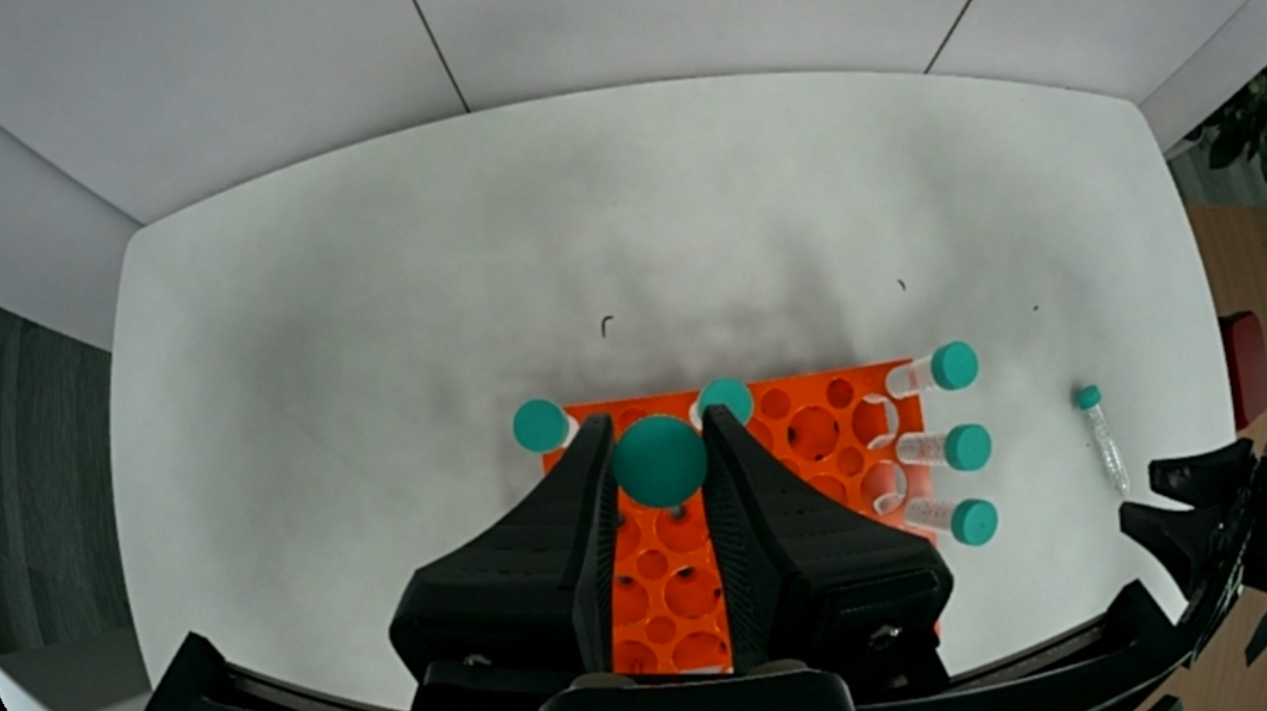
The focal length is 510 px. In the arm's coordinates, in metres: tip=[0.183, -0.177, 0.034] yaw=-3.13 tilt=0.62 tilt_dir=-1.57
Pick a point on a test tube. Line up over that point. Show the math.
Test tube: at (1120, 486)
Spot straight below the gripper: (653, 439)
Gap right in the picture: about 0.384 m
Gap up in the picture: about -0.086 m
Picture right, in the arm's axes = (cos(yaw), sin(yaw)) = (cos(-3.13), sin(-3.13)) = (-1.000, -0.012)
Picture up, in the arm's axes = (-sin(yaw), cos(yaw)) = (0.012, -1.000)
Move = gap right * picture right + gap up * picture up = 0.384 * (-1.000, -0.012) + (-0.086) * (0.012, -1.000) = (-0.385, 0.081) m
New position = tip + move = (0.183, -0.177) + (-0.385, 0.081) = (-0.202, -0.096) m
Length of the move = sqrt((-0.385)^2 + 0.081^2) = 0.393 m
Lined up to begin with (within 0.02 m)? 0.393 >= 0.02, so no
